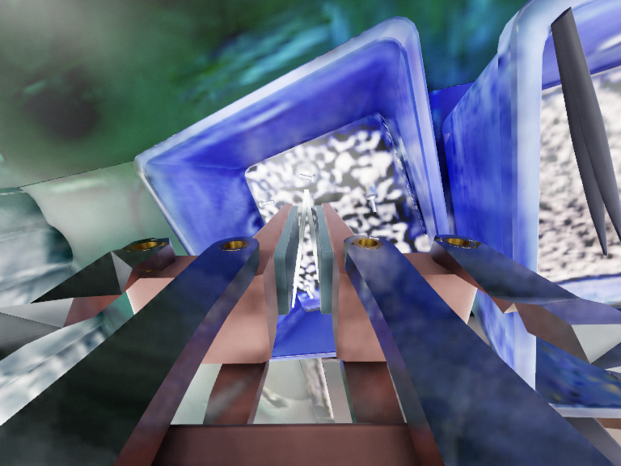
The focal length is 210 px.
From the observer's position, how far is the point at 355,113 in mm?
105

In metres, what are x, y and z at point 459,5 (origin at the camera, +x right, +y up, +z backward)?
(0.071, 0.109, -0.100)

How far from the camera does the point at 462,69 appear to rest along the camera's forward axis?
0.107m

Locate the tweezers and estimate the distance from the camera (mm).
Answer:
(586,148), 70 mm

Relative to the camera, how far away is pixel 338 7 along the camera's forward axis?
111 mm

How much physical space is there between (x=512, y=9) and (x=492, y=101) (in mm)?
74

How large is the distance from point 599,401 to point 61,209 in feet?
1.275

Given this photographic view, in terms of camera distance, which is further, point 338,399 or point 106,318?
point 106,318

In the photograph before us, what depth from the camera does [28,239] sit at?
7.74 inches

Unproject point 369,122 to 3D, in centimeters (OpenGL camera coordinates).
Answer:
(3.1, 5.9, -11.2)

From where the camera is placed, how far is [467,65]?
0.106 m

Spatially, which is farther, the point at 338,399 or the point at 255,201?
the point at 338,399

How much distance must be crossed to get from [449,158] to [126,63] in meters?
0.220

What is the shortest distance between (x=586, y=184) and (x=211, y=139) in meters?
0.149

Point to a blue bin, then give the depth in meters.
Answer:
(174, 171), 0.108 meters

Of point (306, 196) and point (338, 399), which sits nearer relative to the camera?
point (306, 196)

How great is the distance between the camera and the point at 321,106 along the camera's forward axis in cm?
8.9

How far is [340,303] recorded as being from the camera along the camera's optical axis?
0.043m

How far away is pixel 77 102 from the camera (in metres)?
0.164
